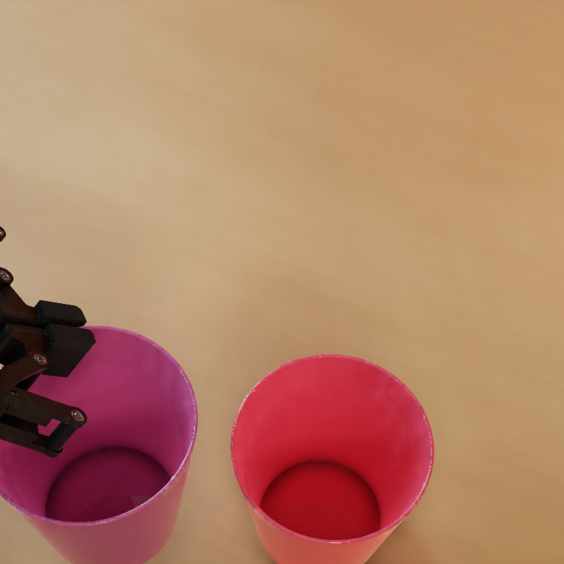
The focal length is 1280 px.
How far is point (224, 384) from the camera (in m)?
0.57
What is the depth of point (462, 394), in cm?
57.5
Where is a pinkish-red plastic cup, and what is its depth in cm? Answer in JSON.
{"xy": [316, 473], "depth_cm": 54.9}
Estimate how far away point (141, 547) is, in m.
0.47
